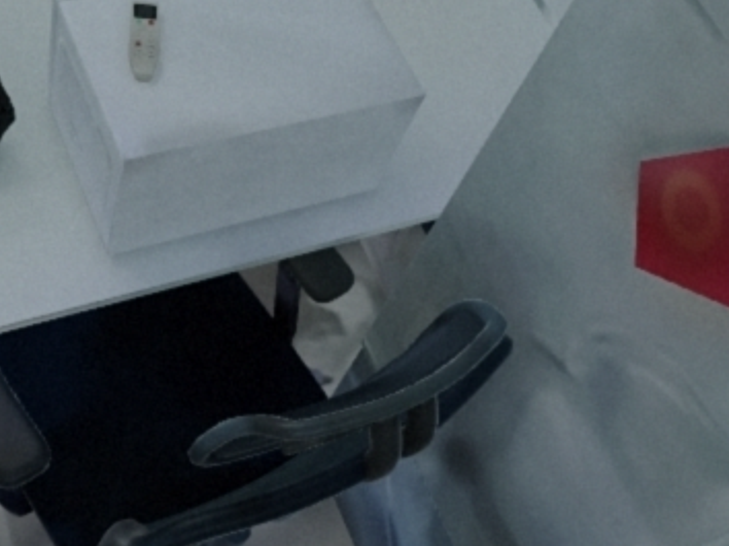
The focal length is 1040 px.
Q: Could you estimate how far the white remote control at pixel 147,58 is from the camera in feet? Round it. Say it as you would aloud.
A: Four feet
Q: Guess how far the office chair at pixel 178,413 is from the lens. Measure in feet. Round it. Say it as you would aloud.
A: Five feet
Q: How far from the camera would you say the spot at pixel 124,437 is in feet? Round it. Say it as you would aloud.
A: Five feet
Q: Which object lies further away from the lens, the spot at pixel 497,326 or the spot at pixel 324,110?
A: The spot at pixel 324,110
Q: From the camera, how far is the spot at pixel 145,433 in feet? Round it. Say it as you would aloud.
A: Five feet
Q: Report the point-to-point distance between the spot at pixel 206,363 and the white remote control at pixel 147,58. Measure in feet. Round it. Say it as you would aloud.
A: Two feet
Q: Measure how far the office chair at pixel 178,413 and the white box at pixel 330,85 are from each other. Measure in feet. Round it. Say it as you would aloud.
A: Two feet
Q: Please identify which of the spot at pixel 206,363 and the white box at pixel 330,85 is nearest the camera.
A: The white box at pixel 330,85
